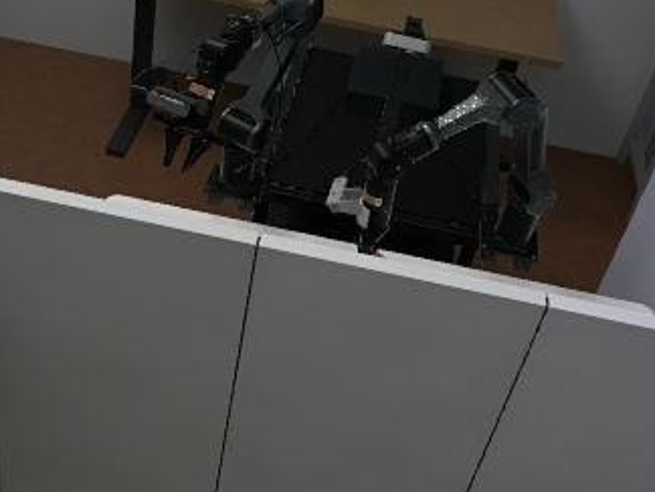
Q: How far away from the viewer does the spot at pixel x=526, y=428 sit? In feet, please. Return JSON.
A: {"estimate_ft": 4.9}
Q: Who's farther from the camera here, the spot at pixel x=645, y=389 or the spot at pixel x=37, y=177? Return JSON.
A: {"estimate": "spot at pixel x=37, y=177"}
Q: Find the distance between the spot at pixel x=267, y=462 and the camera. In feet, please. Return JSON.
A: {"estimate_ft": 5.3}
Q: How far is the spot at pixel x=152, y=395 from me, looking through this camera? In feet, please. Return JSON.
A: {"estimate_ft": 5.1}
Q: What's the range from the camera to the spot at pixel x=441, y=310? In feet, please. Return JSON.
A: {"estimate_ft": 4.5}
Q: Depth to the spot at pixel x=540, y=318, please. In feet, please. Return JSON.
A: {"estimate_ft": 4.5}
